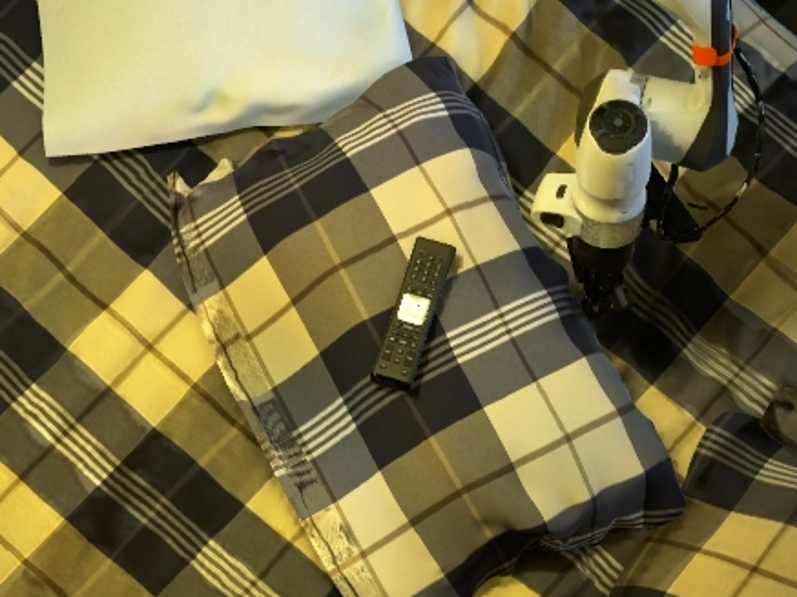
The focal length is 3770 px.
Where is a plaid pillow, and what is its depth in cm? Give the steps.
Pixel: (323, 294)
Edges: (299, 135), (519, 554)
Size in the image = √((519 − 299)² + (554 − 135)²) = 473 px
Real size ≈ 59.9 cm
Distance from the camera = focal length × real size / size in the image = 3770 × 59.9 / 473 = 477.4 cm
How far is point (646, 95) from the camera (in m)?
4.42
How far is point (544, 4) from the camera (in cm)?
481.8
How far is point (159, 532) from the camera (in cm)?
458.8
